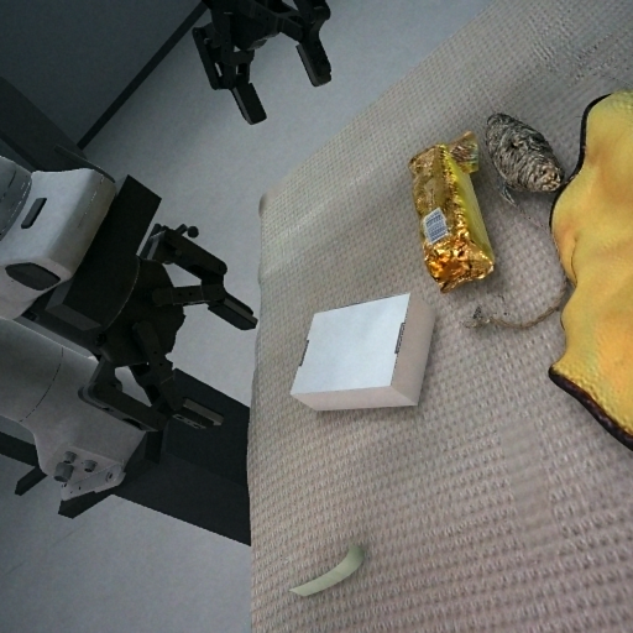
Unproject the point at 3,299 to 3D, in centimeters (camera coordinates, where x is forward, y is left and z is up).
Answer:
(37.6, 18.6, 1.0)

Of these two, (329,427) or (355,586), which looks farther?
(329,427)

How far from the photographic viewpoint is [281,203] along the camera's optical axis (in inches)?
36.97

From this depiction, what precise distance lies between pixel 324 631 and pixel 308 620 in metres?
0.021

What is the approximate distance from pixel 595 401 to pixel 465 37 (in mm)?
567

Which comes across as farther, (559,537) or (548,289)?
(548,289)

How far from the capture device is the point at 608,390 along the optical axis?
40.8cm

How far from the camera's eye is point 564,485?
425 millimetres

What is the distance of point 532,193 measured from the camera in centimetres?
58.2

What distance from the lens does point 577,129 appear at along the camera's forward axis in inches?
22.92

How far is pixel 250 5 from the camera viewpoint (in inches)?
21.60

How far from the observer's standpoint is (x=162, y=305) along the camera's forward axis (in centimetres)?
45.6

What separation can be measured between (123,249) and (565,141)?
42.4cm

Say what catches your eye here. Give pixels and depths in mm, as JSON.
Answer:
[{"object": "white box", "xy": [385, 338], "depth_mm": 564}, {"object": "pale green strip", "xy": [331, 576], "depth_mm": 510}, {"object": "gold foil package", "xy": [440, 226], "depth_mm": 572}]

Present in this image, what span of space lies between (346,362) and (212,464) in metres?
0.373

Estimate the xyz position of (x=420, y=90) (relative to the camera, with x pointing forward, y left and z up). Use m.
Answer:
(0.816, -0.135, 0.291)

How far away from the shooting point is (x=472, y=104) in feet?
2.361

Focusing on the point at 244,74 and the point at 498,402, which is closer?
the point at 498,402
